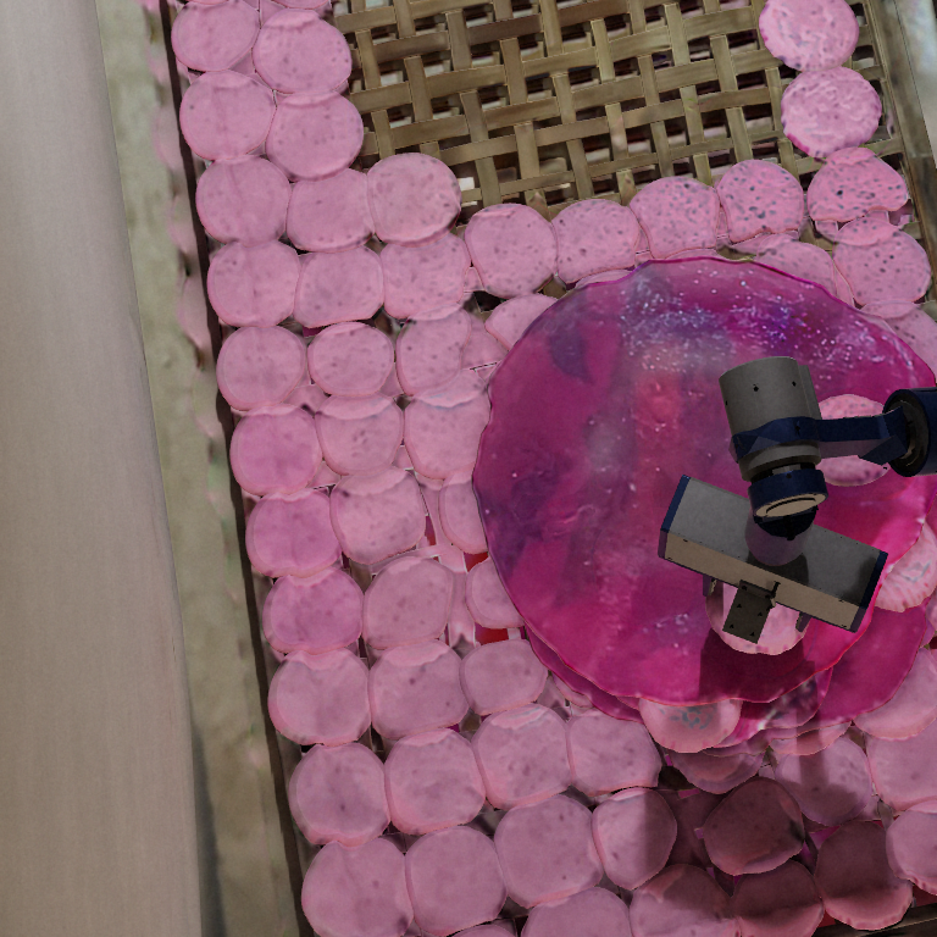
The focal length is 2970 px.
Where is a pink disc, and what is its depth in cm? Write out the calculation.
Position in the image: (405, 214)
Edge pixels: (369, 207), (461, 191)
Span in the image = sqrt((461 - 369)^2 + (207 - 191)^2) = 93 px
True span ≈ 7.6 cm
Depth = focal length * true span / span in the image = 2970 * 7.6 / 93 = 242.7 cm
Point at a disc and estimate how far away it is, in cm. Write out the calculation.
Position in the image: (310, 714)
Edge pixels: (267, 699), (368, 696)
Span in the image = sqrt((368 - 267)^2 + (699 - 696)^2) = 101 px
True span ≈ 7.8 cm
Depth = focal length * true span / span in the image = 2970 * 7.8 / 101 = 229.4 cm
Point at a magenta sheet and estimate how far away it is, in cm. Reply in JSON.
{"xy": [765, 714], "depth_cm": 227.7}
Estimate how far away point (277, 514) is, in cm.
233.6
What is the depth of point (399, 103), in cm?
246.1
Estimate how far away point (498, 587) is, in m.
2.323
